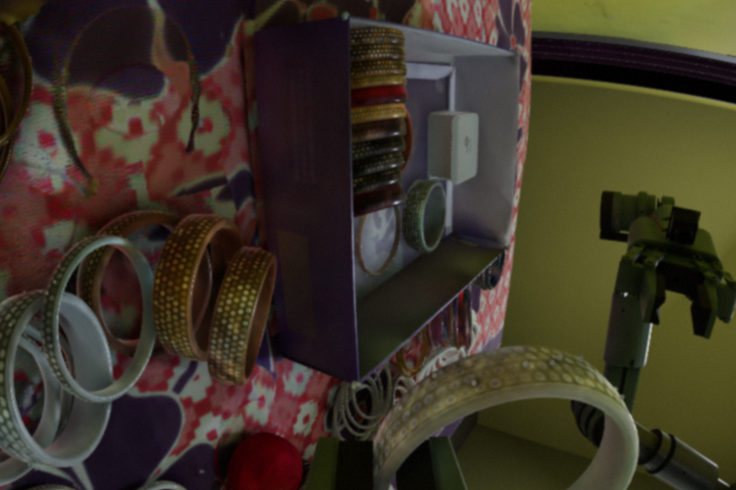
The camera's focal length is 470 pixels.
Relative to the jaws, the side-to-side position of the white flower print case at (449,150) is 0.068 metres to the right.
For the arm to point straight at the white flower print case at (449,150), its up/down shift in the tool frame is 0.029 metres up.
